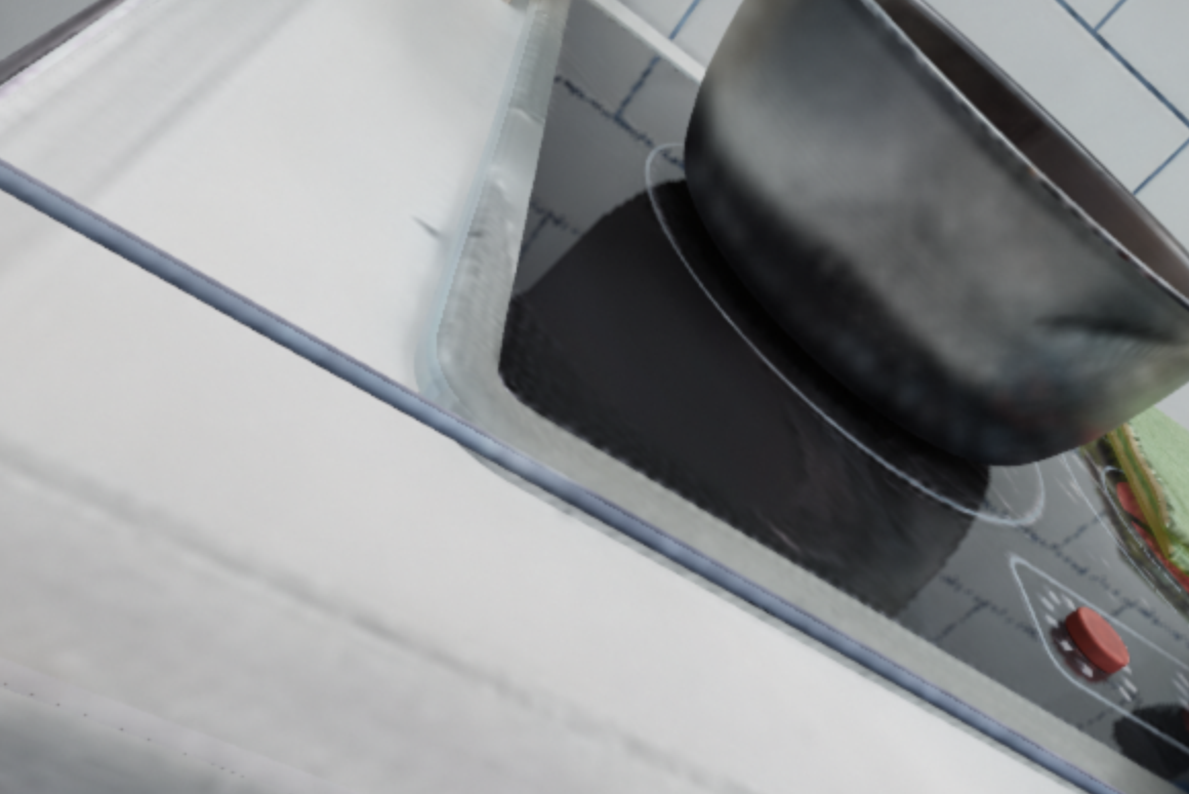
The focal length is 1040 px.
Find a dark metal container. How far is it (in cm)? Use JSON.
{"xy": [935, 175], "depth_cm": 15.0}
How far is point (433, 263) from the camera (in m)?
0.136
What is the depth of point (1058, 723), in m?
0.150
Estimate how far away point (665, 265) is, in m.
0.174
